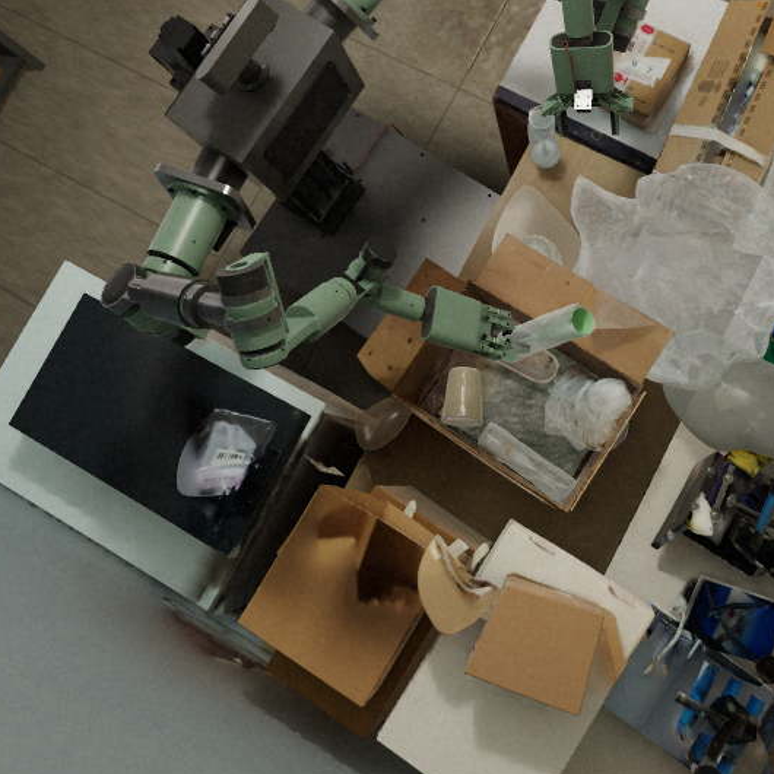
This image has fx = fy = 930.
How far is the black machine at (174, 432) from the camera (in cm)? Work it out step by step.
True size ≈ 57.3 cm
Opposite edges: (46, 359), (273, 489)
Apparent size = √((273 - 46)² + (489 - 359)²) = 262 px
Distance = focal length · true size / apparent size = 930 · 57.3 / 262 = 203.4 cm
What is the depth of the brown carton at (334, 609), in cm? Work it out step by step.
True size ≈ 29.5 cm
Opposite edges: (299, 664), (399, 509)
Apparent size = √((399 - 299)² + (664 - 509)²) = 184 px
Distance = focal length · true size / apparent size = 930 · 29.5 / 184 = 149.1 cm
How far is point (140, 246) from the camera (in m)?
3.070
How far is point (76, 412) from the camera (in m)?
1.956
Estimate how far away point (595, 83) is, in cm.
151.1
